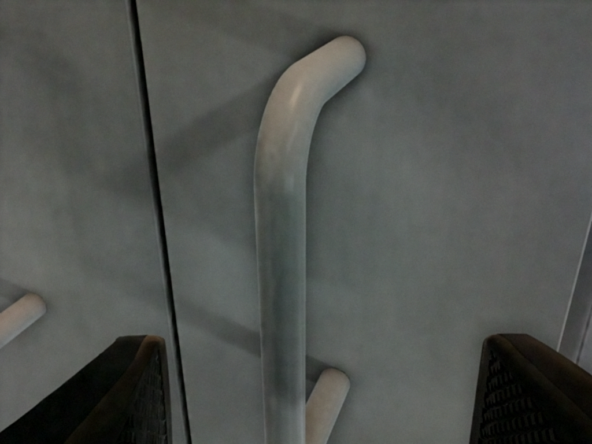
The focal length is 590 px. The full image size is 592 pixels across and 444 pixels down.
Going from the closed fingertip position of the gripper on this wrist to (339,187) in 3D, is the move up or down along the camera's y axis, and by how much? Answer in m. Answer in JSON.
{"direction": "up", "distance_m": 0.029}

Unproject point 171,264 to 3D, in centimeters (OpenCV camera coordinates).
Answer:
(-2.5, 0.9, 12.0)

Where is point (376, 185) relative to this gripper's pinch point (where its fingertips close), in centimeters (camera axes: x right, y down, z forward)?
(1.0, -2.9, 1.6)

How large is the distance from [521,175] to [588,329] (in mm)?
28

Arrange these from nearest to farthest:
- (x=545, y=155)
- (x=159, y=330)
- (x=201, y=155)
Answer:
(x=545, y=155), (x=201, y=155), (x=159, y=330)

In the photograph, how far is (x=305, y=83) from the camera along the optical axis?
6.9cm

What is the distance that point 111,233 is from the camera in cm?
12.2

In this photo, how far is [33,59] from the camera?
4.31 inches

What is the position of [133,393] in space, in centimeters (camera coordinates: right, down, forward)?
(-1.7, 1.8, 6.2)

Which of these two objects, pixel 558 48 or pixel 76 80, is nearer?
pixel 558 48

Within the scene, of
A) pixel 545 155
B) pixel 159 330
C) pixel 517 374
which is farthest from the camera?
pixel 159 330

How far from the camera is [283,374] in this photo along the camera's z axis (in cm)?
8.1

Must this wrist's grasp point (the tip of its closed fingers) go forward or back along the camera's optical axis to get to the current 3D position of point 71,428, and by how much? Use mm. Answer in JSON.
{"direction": "back", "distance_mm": 26}

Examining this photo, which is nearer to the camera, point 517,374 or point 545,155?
point 517,374

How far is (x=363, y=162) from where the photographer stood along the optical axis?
95 mm

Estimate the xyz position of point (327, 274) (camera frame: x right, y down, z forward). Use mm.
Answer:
(6, 10, 107)

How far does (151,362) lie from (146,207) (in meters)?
0.052

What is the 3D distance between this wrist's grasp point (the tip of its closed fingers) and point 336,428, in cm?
4.9

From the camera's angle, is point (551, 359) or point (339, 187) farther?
point (339, 187)

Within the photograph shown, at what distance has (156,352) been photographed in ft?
0.239

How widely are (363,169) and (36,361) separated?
107mm

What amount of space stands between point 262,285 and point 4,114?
0.248 ft

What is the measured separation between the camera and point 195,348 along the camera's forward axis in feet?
0.422

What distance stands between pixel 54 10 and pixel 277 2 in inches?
1.67

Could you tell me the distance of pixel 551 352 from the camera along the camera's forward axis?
68 mm

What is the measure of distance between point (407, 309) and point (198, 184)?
44 mm

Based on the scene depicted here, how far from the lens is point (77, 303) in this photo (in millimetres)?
136
